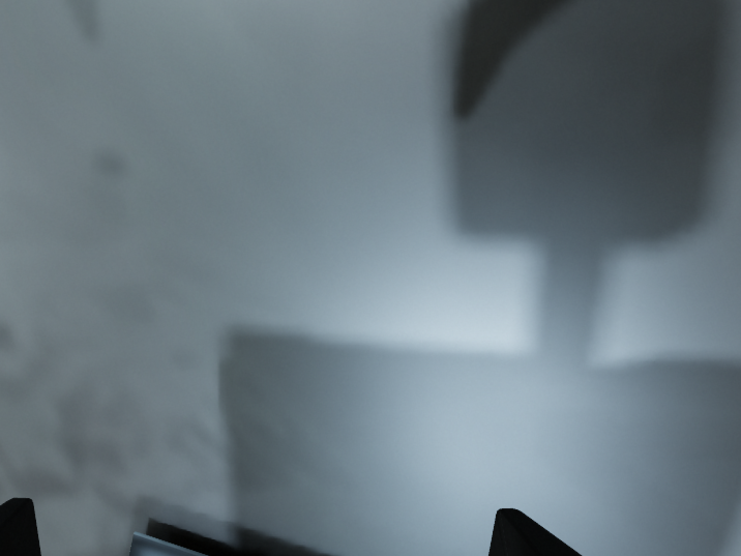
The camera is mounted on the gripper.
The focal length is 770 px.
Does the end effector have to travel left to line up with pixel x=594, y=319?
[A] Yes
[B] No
[B] No
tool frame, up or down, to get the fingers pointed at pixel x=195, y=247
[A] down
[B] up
[B] up
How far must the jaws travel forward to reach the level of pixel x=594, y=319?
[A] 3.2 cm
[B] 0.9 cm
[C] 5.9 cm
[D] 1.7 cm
[C] 5.9 cm
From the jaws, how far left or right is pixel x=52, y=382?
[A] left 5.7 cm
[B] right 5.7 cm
[A] left 5.7 cm
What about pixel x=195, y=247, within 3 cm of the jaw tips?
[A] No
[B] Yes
[A] No
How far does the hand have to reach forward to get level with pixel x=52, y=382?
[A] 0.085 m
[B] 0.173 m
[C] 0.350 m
[A] 0.085 m
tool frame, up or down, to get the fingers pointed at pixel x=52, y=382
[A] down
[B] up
[A] down
